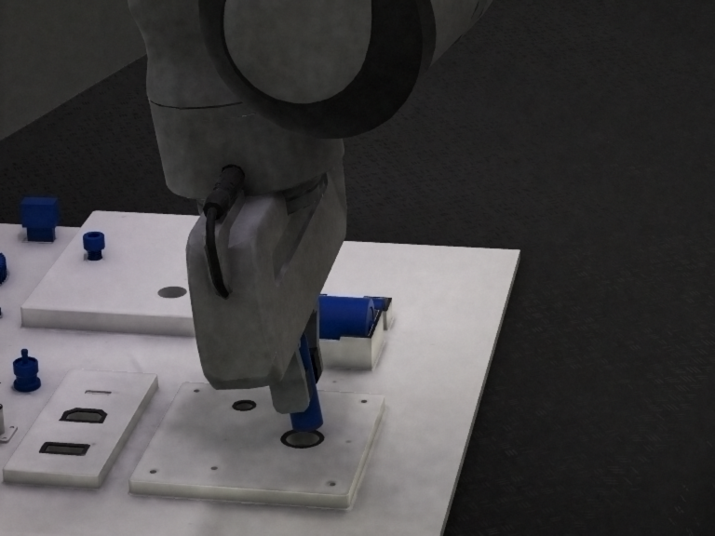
Q: From the camera's point of view, which is nearer: the spot at (360, 279) or the spot at (214, 471)?
A: The spot at (214, 471).
Q: quick q: the blue screw at pixel (93, 245) under 0.6 metres from the cam?
A: No.
Q: I need to know if the spot at (246, 503) is closer than 2 metres to the camera.
A: Yes.
Q: Given 0.7 metres, is the blue stepped cylinder at pixel (25, 383) nearer the camera than that?
A: No.
